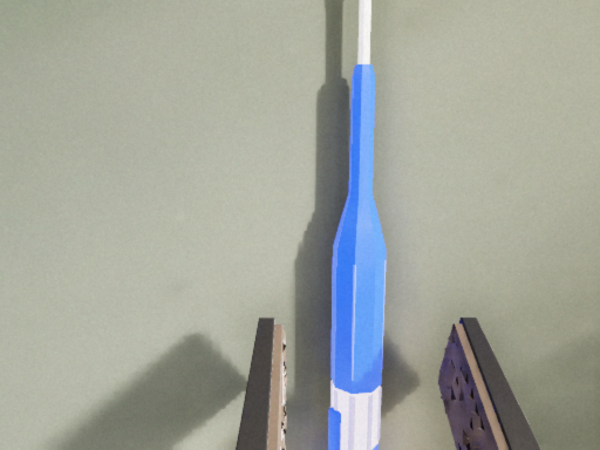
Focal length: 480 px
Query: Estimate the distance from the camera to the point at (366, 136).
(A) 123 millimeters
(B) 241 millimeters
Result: A
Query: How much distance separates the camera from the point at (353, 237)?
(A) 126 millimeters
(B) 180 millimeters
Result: A
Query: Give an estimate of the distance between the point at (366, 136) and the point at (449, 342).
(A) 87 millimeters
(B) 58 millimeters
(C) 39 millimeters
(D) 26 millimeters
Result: B
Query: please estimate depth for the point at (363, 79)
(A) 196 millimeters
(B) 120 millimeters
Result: B
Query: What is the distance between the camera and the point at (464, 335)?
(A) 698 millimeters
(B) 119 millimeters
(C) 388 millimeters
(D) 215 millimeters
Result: B
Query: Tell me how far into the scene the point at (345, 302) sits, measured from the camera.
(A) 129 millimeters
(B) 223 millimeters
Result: A
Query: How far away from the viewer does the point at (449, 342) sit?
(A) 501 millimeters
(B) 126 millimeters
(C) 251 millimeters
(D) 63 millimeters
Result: B
